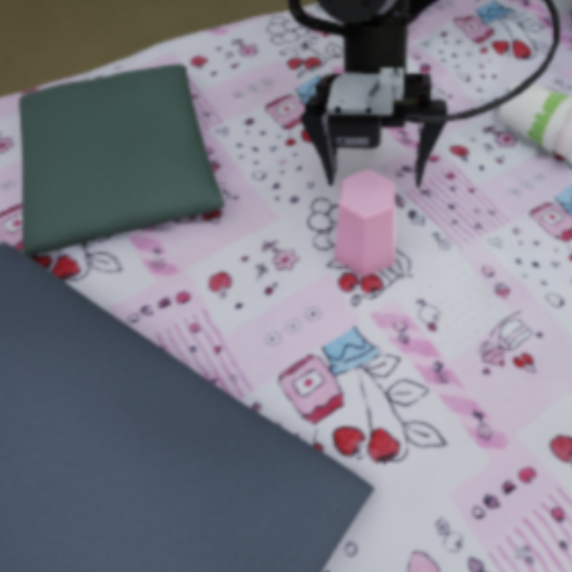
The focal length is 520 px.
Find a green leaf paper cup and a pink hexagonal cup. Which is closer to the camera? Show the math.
Green leaf paper cup: pixel (534, 121), depth ≈ 63.0 cm
Pink hexagonal cup: pixel (363, 210), depth ≈ 46.0 cm
Compare the depths: 46.0 < 63.0
Closer: pink hexagonal cup
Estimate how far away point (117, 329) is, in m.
0.438
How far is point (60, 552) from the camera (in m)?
0.276
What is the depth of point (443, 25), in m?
0.786
